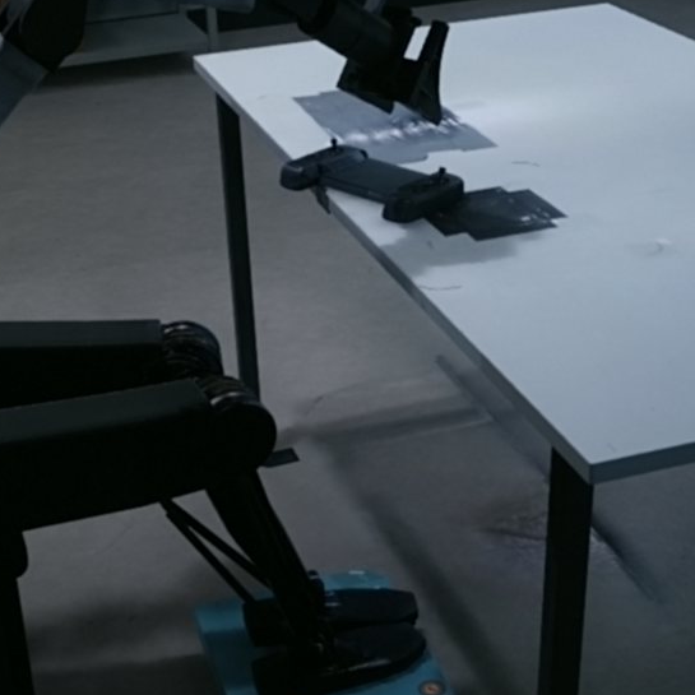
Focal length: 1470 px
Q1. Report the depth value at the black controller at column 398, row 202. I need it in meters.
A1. 1.70m

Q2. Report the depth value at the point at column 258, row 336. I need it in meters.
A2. 3.18m

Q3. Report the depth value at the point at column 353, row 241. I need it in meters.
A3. 3.64m

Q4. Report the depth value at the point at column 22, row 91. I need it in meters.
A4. 1.43m

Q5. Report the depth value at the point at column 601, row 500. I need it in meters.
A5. 2.56m

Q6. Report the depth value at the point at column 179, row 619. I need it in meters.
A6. 2.29m

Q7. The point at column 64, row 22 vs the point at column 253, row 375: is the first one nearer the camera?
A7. yes

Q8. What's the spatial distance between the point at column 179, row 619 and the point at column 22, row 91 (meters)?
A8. 1.10m

